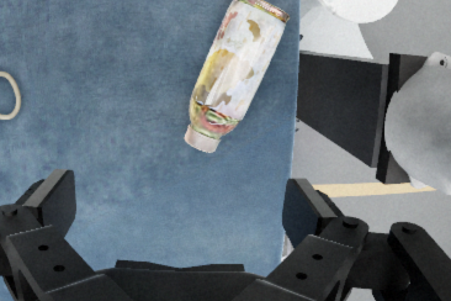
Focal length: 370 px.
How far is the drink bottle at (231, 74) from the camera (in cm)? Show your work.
Physical span ≈ 15.1 cm
Edge pixels: (205, 135), (263, 1)
Span in pixels = √((263 − 205)² + (135 − 1)²) = 146 px
Depth = focal length × physical span / span in pixels = 370 × 15.1 / 146 = 38.3 cm
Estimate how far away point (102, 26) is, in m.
0.41
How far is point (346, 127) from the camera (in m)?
0.54
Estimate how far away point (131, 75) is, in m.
0.42
